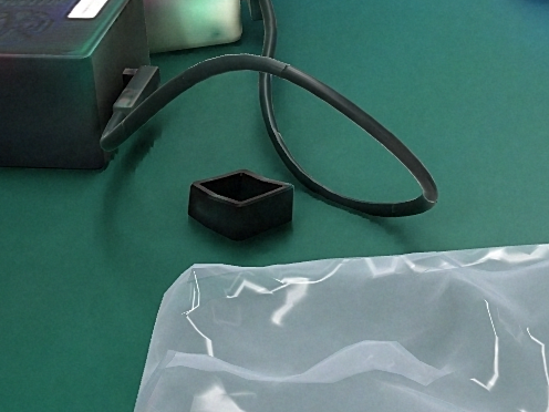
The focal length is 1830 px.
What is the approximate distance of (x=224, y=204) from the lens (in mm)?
615

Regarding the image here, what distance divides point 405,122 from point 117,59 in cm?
11.2

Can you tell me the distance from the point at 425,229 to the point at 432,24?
0.597 ft

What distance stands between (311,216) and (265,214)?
2.4 centimetres

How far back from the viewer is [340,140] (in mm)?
690

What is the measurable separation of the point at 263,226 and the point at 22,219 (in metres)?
0.089

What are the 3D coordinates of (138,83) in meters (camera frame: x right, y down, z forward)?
(-0.051, -0.046, 0.687)

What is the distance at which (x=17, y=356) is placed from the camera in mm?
570

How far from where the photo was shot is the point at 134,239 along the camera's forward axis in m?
0.631

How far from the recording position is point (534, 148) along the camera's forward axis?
673 millimetres

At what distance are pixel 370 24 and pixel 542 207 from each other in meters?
0.182

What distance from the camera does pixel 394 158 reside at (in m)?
0.673

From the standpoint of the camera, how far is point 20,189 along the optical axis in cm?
67.0

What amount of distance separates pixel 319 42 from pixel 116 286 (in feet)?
0.681

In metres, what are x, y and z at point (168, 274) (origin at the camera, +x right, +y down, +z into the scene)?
(-0.035, 0.023, 0.609)

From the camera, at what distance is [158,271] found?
2.002ft

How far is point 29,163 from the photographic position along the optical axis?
2.239ft

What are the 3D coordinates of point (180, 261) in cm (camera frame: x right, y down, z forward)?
(-3.1, 1.9, 61.5)
